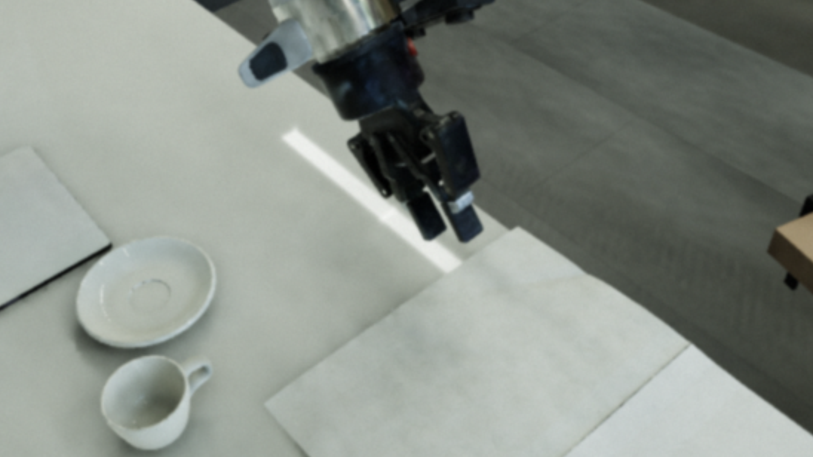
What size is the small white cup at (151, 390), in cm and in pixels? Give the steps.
True size ≈ 6.6 cm
Edge pixels: (126, 440), (169, 358)
Size in the image = √((169 - 126)² + (440 - 358)²) = 93 px
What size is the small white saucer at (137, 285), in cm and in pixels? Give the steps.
True size ≈ 12.2 cm
Edge pixels: (80, 324), (210, 259)
Size in the image = √((210 - 80)² + (324 - 259)²) = 145 px
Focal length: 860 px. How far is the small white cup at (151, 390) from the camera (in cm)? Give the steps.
Distance = focal length · true size / size in the image = 860 · 6.6 / 93 = 61.0 cm
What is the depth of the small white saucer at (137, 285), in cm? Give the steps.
Distance = focal length · true size / size in the image = 860 · 12.2 / 145 = 72.4 cm
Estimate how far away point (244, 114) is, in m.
0.943
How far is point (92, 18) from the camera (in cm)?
112.0
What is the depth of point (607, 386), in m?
0.649
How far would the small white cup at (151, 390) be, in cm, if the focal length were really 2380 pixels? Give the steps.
Distance = focal length · true size / size in the image = 2380 · 6.6 / 93 = 168.9 cm
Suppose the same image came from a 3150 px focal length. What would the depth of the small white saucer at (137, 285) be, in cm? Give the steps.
Distance = focal length · true size / size in the image = 3150 · 12.2 / 145 = 265.0 cm
